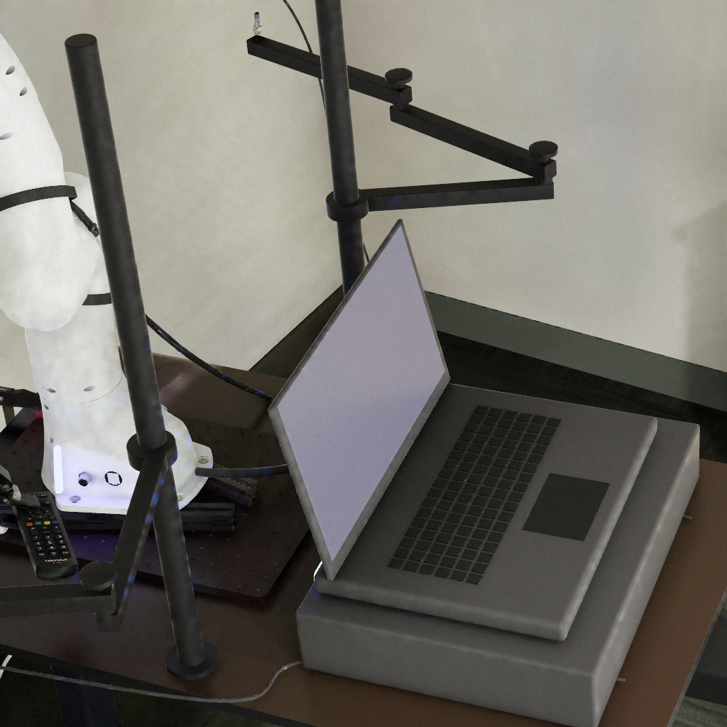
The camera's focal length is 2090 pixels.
[INFO] sensor-to-remote control seen at (51,564) distance: 2.41 m
[INFO] depth order the point at (417,62) vs the laptop seen at (424,536) - farther: the point at (417,62)
[INFO] range to the point at (354,538): 2.43 m
[INFO] the point at (96,467) distance to camera: 2.63 m
